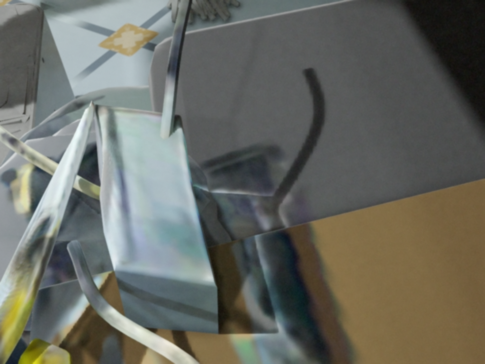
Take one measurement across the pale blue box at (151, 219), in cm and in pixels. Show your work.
Physical span ≈ 14.4 cm
Edges: (128, 108), (175, 330)
Span in pixels = √((175 − 128)² + (330 − 108)²) = 227 px
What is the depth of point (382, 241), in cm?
42.6
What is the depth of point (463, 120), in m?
0.55
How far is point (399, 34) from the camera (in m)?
0.64
